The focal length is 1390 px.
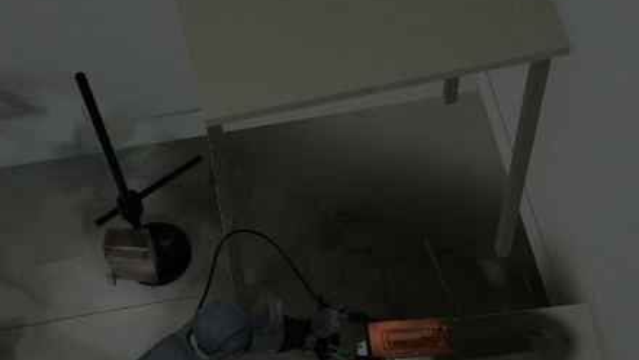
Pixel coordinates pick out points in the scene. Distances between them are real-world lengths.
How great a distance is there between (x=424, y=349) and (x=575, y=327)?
28.9cm

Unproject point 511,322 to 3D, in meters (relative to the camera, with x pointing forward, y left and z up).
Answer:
(2.556, -0.355, -0.264)

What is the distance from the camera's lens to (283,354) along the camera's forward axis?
8.610 ft

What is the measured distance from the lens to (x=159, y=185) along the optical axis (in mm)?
2855

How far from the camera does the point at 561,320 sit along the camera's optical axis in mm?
2557

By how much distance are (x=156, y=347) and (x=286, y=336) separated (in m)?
0.227

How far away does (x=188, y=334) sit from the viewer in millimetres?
2409

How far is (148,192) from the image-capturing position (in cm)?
284.7

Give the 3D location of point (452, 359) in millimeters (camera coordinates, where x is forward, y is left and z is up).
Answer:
(2520, -242, -326)

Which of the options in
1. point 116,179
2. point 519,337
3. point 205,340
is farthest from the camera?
point 116,179

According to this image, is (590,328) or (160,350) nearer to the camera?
(160,350)

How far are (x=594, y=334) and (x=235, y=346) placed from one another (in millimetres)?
668

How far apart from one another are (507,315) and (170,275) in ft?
2.621

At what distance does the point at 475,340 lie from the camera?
2539mm

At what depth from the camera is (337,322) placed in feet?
7.907

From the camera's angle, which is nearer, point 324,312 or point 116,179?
point 324,312

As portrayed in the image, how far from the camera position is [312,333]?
241.6 centimetres
